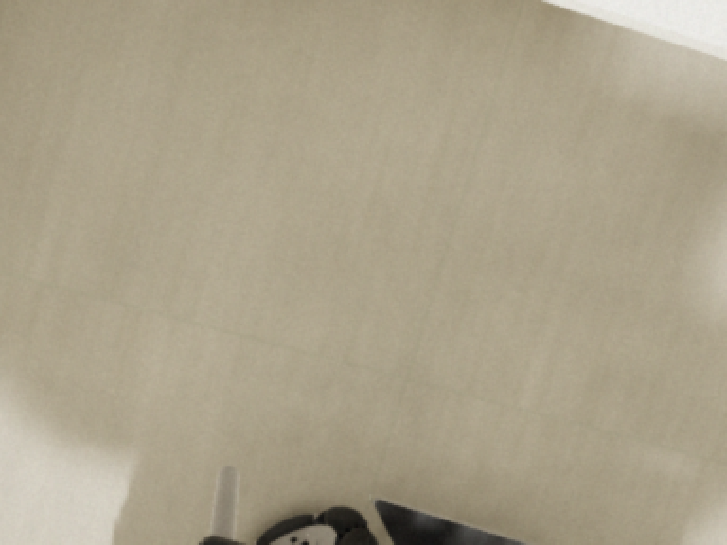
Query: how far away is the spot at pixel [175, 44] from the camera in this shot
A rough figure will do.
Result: 99 cm.
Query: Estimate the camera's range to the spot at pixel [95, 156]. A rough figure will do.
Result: 100 cm.
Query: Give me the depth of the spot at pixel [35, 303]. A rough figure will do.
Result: 102 cm.
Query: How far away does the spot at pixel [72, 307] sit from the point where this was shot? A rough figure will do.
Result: 102 cm.
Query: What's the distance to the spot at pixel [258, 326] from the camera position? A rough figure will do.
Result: 104 cm.
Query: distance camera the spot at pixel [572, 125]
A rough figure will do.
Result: 104 cm.
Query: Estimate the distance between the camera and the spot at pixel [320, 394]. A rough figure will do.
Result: 106 cm.
